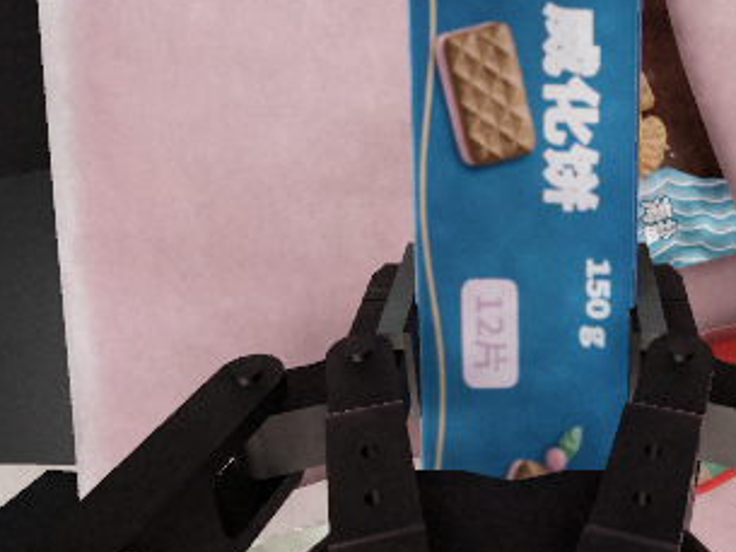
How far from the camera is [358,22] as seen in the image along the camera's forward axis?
0.429 m

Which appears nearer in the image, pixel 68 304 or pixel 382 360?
pixel 382 360

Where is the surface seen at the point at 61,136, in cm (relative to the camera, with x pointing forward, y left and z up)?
(48.5, 16.2, 8.0)

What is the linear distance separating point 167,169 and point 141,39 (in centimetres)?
7.1

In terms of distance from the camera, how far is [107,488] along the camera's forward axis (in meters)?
0.129

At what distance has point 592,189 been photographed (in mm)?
144

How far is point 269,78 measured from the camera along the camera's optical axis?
1.471 ft

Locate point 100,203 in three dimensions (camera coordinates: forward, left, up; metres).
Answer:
(0.490, 0.143, 0.043)

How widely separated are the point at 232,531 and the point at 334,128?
32.8 cm

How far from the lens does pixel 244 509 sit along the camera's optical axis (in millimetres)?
148

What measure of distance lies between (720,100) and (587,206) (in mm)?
299

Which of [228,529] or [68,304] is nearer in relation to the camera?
[228,529]

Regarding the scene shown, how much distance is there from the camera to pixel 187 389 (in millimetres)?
509

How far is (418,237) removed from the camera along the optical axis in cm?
15.6

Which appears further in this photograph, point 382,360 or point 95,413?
point 95,413

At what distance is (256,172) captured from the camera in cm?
46.4

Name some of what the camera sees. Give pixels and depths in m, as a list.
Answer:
- blue cookie box [510,83]: 0.143 m

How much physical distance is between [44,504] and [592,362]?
0.831 m
